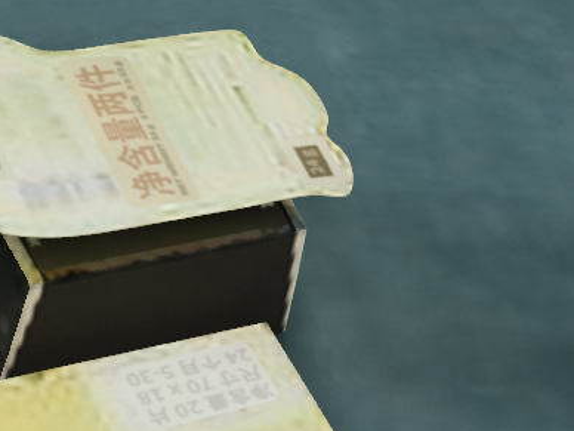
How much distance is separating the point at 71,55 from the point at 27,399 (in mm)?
109

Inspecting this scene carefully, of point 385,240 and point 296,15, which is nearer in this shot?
point 385,240

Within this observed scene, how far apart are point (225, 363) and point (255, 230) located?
0.131 feet

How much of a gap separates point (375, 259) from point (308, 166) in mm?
78

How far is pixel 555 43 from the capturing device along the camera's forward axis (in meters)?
0.84

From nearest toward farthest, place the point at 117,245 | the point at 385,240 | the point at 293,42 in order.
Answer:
the point at 117,245
the point at 385,240
the point at 293,42

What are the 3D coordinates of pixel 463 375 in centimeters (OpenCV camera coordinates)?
(5.5, 5.0, 70.2)

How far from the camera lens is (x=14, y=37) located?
76.9 centimetres

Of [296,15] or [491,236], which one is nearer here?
[491,236]

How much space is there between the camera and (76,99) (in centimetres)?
65.9

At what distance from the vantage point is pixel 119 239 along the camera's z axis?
643 millimetres

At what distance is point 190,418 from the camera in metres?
0.64

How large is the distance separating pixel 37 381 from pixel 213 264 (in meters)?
0.06

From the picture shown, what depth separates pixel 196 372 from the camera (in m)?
0.65

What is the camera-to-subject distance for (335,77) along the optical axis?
79.4 cm

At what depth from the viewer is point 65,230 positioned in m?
0.62

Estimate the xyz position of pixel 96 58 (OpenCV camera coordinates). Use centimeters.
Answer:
(-5.7, -4.7, 67.5)

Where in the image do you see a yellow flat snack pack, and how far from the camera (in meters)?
[8, 175], 0.630 meters
